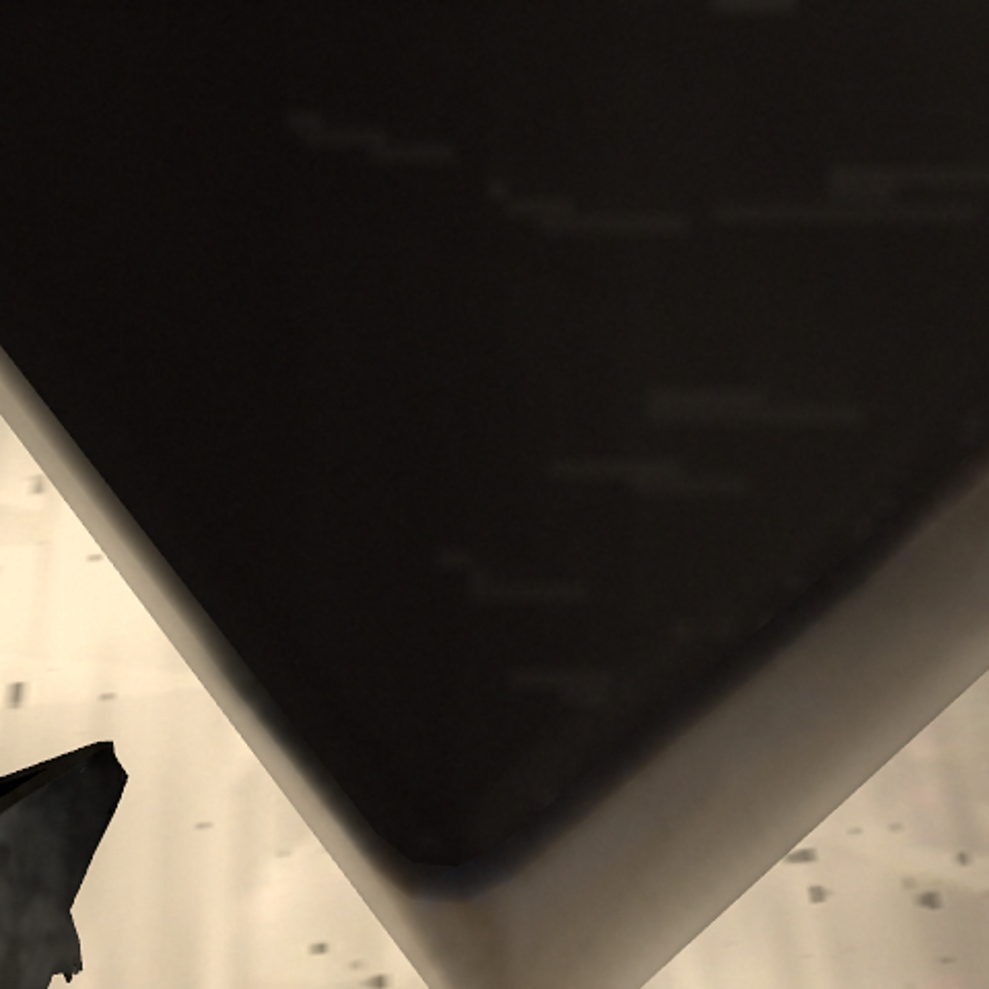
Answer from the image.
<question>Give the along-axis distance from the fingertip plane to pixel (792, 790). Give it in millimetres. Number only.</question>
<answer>19</answer>
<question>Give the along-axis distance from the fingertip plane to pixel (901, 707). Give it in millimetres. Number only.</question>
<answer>38</answer>
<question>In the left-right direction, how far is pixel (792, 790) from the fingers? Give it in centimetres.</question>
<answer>right by 2.6</answer>
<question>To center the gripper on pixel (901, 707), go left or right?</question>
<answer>right</answer>
